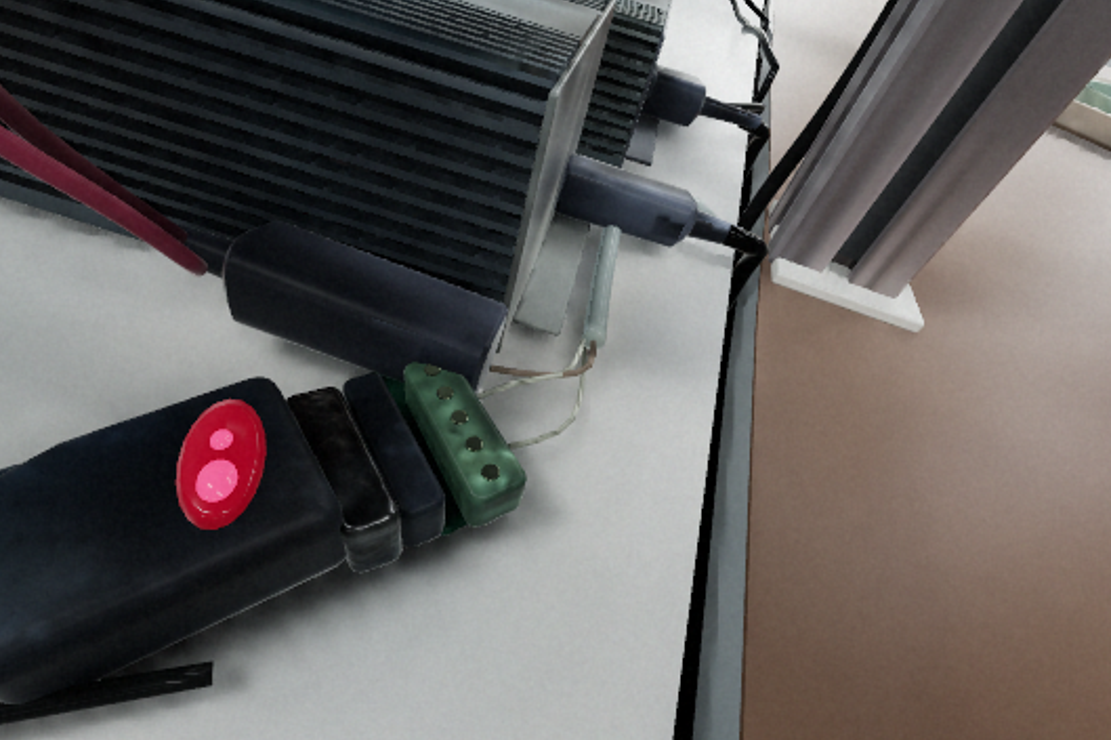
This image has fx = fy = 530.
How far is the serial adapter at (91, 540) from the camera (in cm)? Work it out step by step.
True size ≈ 2.9 cm
Edges: (54, 446), (140, 659)
Size in the image = sqrt((140 - 54)^2 + (659 - 446)^2) = 230 px
Distance from the camera = focal length * true size / size in the image = 530 * 2.9 / 230 = 6.7 cm
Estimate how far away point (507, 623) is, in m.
0.080
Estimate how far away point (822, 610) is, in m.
0.091
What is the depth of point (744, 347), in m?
0.154
